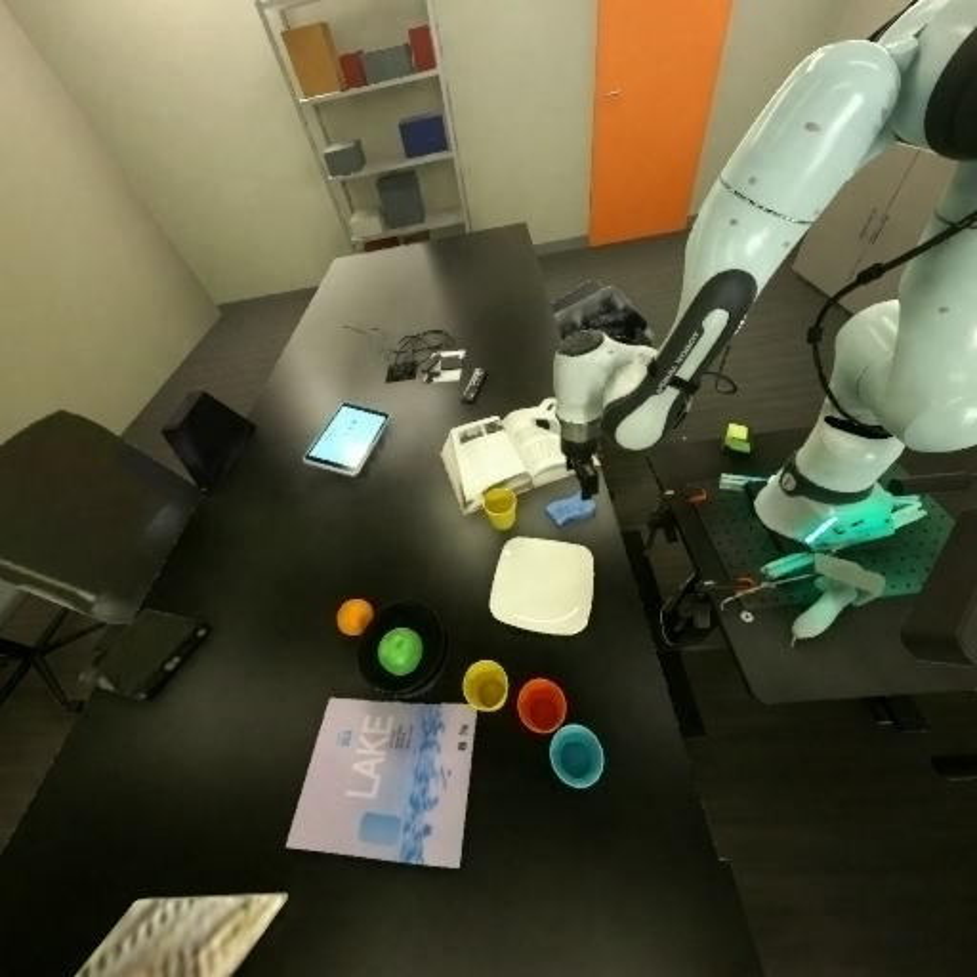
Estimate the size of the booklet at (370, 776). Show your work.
Real span ≈ 28.7 cm
Edge pixels: (307, 769), (467, 787)
Span in pixels = √((467 - 307)² + (787 - 769)²) = 161 px
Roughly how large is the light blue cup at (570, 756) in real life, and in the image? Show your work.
Real span ≈ 8.1 cm
Edge pixels: (549, 756), (602, 756)
Span in pixels = 602 - 549 = 53 px
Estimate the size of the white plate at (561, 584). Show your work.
Real span ≈ 21.3 cm
Edge pixels: (494, 577), (593, 594)
Span in pixels = √((593 - 494)² + (594 - 577)²) = 100 px
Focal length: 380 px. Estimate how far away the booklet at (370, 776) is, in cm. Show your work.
Distance = focal length · real span / span in pixels = 380 · 28.7 / 161 = 67.7 cm
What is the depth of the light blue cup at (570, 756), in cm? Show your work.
Distance = focal length · real span / span in pixels = 380 · 8.1 / 53 = 58.1 cm
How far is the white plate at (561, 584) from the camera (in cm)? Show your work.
Distance = focal length · real span / span in pixels = 380 · 21.3 / 100 = 80.9 cm
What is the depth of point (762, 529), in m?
0.799
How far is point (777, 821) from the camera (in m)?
1.065
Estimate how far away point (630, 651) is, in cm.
72.4
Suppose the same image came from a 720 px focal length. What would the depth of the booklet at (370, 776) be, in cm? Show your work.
Distance = focal length · real span / span in pixels = 720 · 28.7 / 161 = 128.3 cm
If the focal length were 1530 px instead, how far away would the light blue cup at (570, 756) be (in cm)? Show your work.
Distance = focal length · real span / span in pixels = 1530 · 8.1 / 53 = 233.8 cm
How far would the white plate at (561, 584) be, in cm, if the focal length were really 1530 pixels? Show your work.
Distance = focal length · real span / span in pixels = 1530 · 21.3 / 100 = 325.9 cm
